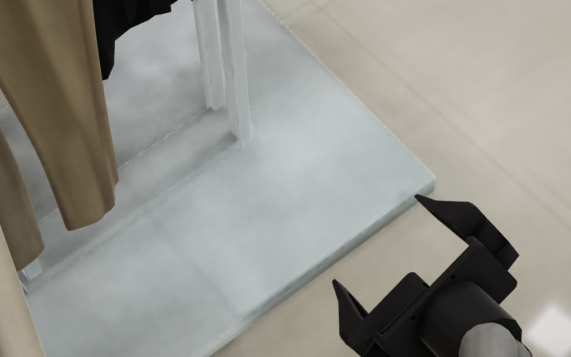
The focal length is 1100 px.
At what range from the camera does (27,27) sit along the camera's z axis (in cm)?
111.5

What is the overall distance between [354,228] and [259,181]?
0.174 metres

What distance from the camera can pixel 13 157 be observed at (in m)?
1.239

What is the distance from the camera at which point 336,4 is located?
80.00 inches

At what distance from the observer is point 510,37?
1.981 m

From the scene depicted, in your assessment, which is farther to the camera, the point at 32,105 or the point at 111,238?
the point at 111,238

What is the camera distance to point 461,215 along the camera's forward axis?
0.792 m

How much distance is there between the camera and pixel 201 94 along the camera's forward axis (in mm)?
1879

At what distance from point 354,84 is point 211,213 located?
0.371 metres

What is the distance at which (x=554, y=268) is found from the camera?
5.623 feet

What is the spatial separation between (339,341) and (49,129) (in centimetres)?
61.1

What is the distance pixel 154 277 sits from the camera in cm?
168.1

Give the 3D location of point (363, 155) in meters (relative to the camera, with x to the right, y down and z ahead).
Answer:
(0.127, -0.037, 1.803)

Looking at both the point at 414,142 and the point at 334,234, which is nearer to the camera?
the point at 334,234

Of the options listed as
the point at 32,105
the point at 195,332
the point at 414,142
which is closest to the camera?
the point at 32,105

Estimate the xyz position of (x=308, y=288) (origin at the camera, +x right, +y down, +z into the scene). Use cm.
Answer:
(3.6, 17.0, 170.0)

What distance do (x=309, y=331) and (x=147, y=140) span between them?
1.401 feet

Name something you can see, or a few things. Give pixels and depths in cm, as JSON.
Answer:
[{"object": "hanging garment", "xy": [156, 2], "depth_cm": 158.6}, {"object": "cart", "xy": [23, 355], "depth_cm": 57.3}]
